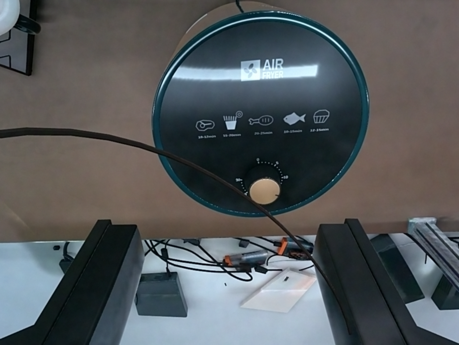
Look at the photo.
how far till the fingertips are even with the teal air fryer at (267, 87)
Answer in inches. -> About 6.6in
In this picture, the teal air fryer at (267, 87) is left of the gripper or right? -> Right
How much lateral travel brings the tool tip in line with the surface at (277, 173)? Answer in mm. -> Right: 52mm
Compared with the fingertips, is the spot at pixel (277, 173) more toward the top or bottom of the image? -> Top
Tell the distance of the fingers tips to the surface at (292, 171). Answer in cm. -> About 19.7cm
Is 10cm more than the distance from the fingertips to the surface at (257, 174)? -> Nope
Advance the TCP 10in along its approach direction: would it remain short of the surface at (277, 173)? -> Nope
